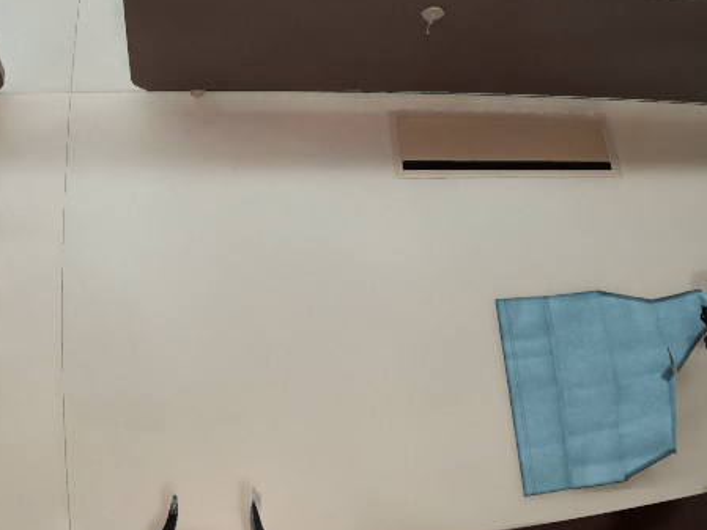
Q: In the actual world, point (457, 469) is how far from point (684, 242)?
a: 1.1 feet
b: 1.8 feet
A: b: 1.8 feet
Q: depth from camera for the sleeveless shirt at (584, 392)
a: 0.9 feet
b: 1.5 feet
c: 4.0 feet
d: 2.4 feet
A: c: 4.0 feet
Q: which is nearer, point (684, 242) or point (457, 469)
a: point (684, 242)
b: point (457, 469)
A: b: point (457, 469)
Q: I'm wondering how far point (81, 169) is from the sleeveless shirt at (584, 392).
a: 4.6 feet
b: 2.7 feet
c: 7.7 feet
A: b: 2.7 feet
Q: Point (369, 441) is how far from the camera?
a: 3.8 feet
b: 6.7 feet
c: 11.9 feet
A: a: 3.8 feet
